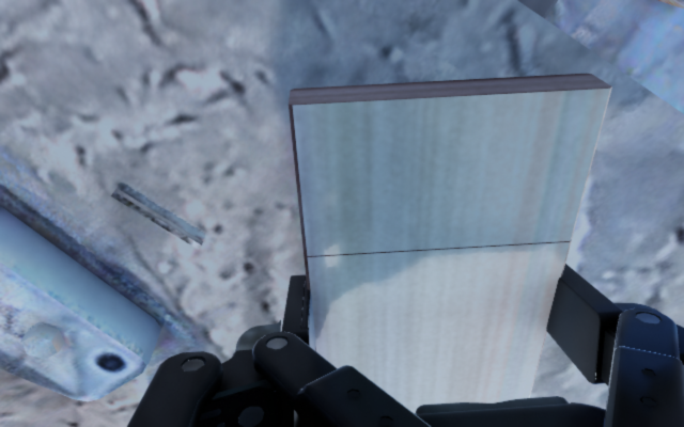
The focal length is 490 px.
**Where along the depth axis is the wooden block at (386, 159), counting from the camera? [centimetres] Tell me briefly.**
The distance from the camera to the wooden block at (386, 159) is 12 cm.

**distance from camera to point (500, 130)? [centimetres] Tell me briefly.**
The camera is separated from point (500, 130) by 12 cm.

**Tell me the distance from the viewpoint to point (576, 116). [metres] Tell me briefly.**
Point (576, 116) has a depth from the camera of 0.12 m.

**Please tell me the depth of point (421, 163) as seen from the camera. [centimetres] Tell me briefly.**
Point (421, 163) lies at roughly 12 cm from the camera.

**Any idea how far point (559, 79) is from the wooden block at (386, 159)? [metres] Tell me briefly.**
The segment joining point (559, 79) and the wooden block at (386, 159) has a length of 0.05 m.

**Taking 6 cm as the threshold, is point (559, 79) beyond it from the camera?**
yes

